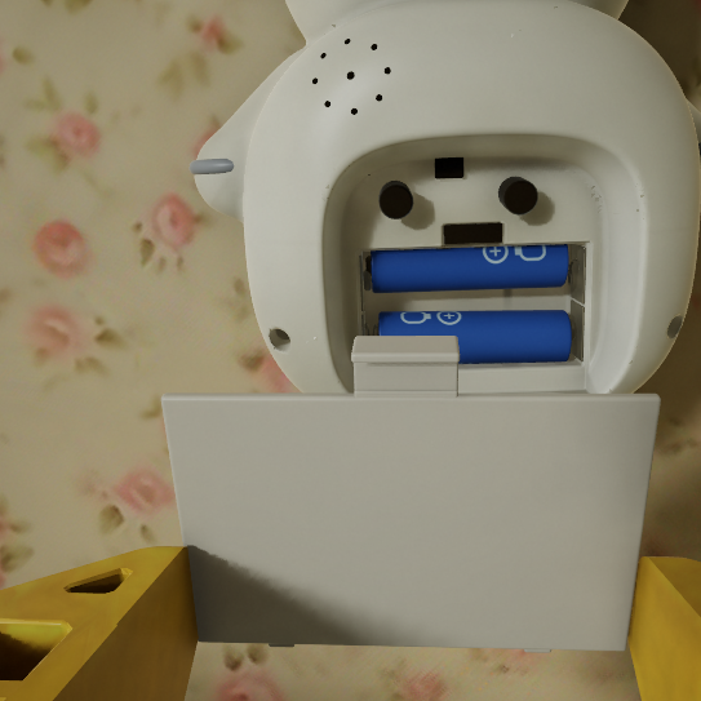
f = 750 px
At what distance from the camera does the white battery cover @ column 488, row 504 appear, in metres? ~0.088 m
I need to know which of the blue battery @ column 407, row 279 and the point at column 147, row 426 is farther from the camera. the point at column 147, row 426
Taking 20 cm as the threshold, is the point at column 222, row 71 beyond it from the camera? yes
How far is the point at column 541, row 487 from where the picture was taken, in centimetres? ~8.6 cm
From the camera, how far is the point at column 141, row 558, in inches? ~3.5 in
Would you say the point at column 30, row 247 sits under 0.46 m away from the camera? yes
